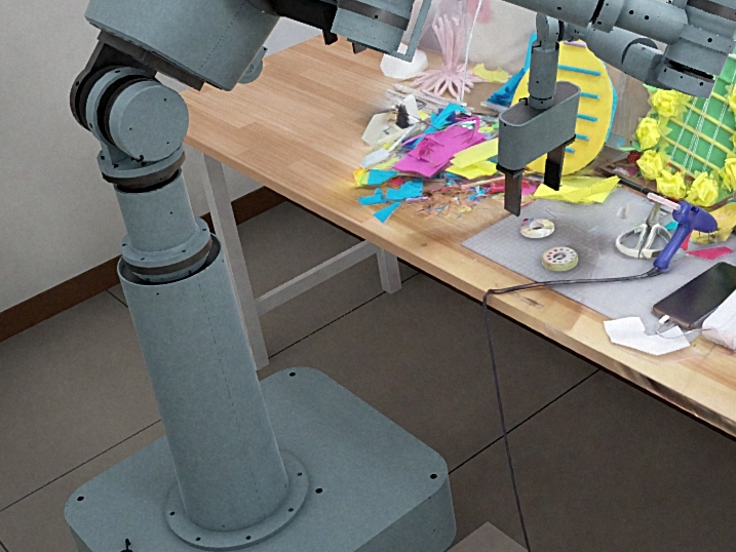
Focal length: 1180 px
(1) Is the point at (540, 76) further away from the camera than the pale pink fringed craft at (444, 15)? Format: JSON
Solution: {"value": false}
(2) which of the point at (470, 82) and the point at (275, 445) does the camera see from farther away
Format: JSON
Solution: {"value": "point at (470, 82)"}
(3) By how much does the camera's distance to the point at (593, 182) exceed its distance to the point at (371, 18) (centimetres)? Format: JSON
Solution: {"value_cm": 67}
